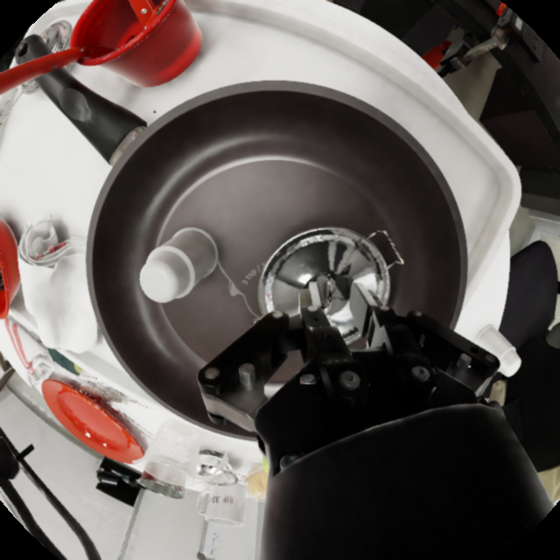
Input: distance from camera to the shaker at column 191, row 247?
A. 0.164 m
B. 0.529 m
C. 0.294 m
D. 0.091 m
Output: A
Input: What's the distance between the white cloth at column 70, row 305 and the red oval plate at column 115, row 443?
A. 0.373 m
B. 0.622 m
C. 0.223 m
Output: A
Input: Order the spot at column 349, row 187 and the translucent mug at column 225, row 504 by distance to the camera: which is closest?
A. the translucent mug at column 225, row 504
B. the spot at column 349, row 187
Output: B
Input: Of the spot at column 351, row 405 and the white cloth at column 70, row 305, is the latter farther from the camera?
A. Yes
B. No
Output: A
